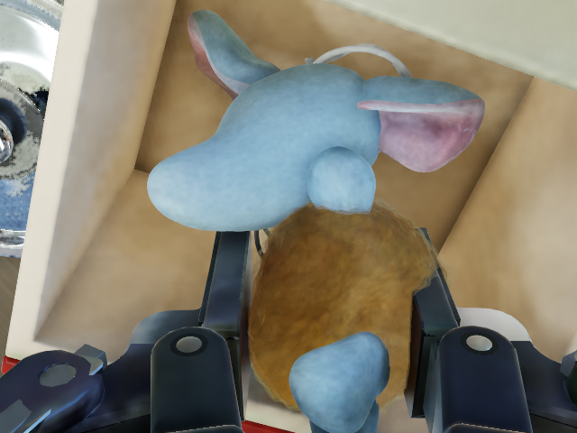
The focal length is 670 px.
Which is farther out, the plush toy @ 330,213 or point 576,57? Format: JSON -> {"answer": "plush toy @ 330,213"}
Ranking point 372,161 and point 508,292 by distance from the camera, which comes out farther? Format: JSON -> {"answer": "point 508,292"}
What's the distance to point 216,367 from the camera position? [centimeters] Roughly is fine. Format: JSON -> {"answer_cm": 10}
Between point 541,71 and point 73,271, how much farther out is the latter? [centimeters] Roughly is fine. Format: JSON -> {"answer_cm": 7}
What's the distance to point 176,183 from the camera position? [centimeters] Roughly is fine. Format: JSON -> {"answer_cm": 12}
